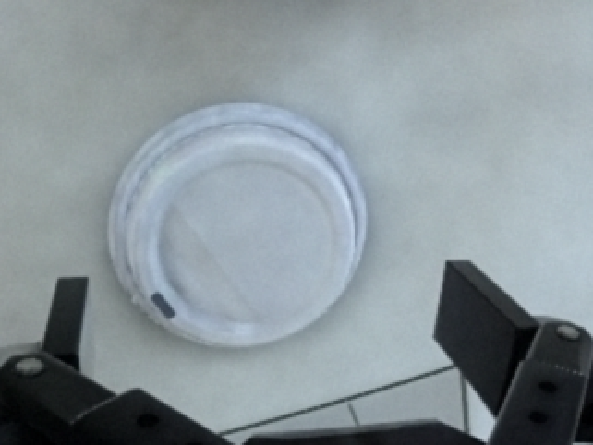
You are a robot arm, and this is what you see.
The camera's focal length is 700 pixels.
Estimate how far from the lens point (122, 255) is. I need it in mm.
237 millimeters.
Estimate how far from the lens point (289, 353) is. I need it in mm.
270 millimeters.
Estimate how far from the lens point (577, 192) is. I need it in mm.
271 millimeters.
